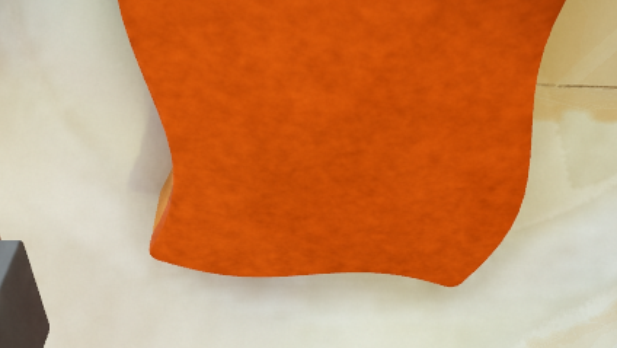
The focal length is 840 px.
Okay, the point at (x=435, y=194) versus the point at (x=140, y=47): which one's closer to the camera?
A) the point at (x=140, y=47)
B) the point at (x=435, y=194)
A
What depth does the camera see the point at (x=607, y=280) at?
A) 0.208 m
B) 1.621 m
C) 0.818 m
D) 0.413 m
A
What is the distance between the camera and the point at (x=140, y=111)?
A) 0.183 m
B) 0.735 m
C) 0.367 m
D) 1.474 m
A
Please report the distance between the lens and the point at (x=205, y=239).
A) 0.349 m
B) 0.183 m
B
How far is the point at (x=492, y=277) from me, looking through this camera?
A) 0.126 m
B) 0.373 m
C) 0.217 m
C
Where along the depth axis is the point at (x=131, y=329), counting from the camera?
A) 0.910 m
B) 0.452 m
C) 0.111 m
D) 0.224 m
D
